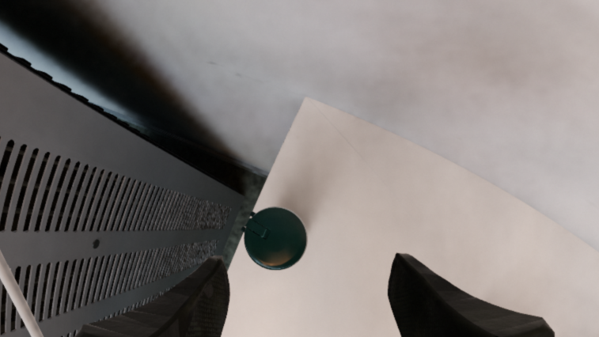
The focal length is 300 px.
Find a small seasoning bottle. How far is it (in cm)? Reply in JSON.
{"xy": [281, 238], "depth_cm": 16.3}
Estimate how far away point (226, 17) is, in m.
0.179
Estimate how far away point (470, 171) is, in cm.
27.4
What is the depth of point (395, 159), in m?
0.272
